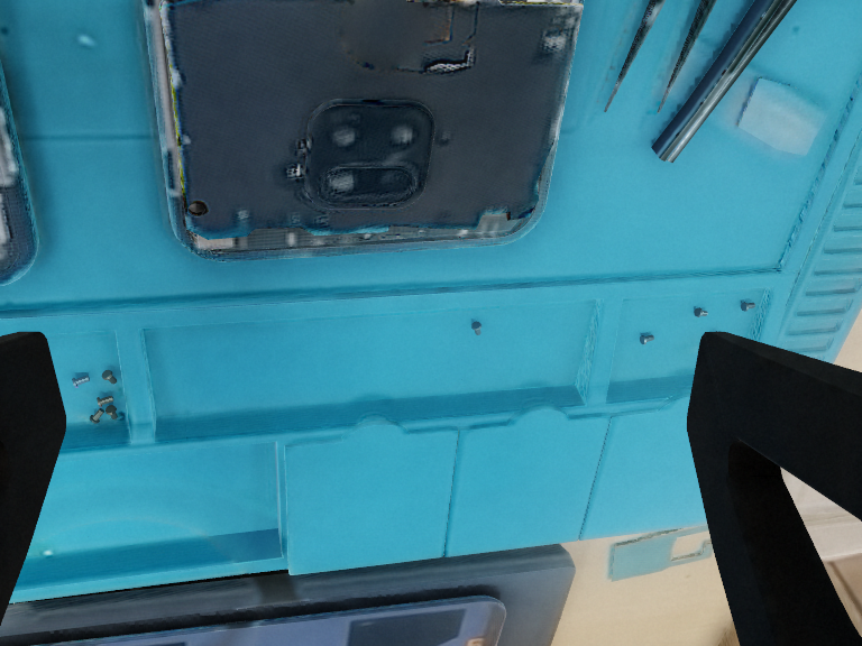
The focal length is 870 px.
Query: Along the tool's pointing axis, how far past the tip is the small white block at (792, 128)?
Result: Depth-wise, along the approach, the small white block at (792, 128) lies in front of the fingers by 0.093 m.
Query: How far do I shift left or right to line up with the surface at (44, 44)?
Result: The horizontal offset in the image from the tool tip to the surface at (44, 44) is 0.058 m left.
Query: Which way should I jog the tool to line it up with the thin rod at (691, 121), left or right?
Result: In the photo, the thin rod at (691, 121) is found to the right of the gripper.
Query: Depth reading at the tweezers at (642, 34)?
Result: The picture puts the tweezers at (642, 34) at a depth of 0.162 m.
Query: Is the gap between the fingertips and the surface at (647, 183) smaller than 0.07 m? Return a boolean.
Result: False
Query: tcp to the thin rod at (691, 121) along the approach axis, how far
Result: The fingertips would draw level with the thin rod at (691, 121) after a forward move of 0.081 m.
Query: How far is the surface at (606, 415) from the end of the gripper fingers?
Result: The gap between the jaw tips and the surface at (606, 415) is about 0.127 m.
